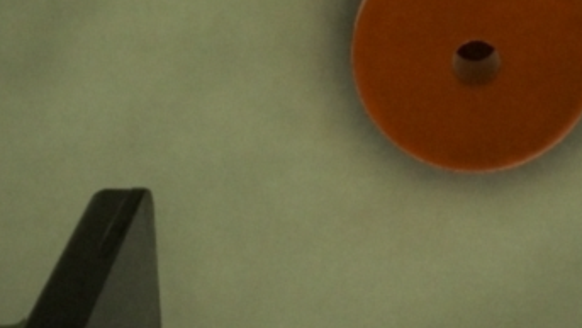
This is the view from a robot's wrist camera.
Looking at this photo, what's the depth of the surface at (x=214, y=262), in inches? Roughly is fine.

Its depth is about 10 in.

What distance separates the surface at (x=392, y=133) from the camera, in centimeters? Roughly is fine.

Roughly 23 cm.

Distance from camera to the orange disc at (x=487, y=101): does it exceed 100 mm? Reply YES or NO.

YES

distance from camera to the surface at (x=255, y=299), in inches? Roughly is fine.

Depth: 10 in.

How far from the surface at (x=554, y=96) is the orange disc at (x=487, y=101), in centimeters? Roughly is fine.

They're about 1 cm apart.

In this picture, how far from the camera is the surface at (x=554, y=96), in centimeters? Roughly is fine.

About 22 cm.

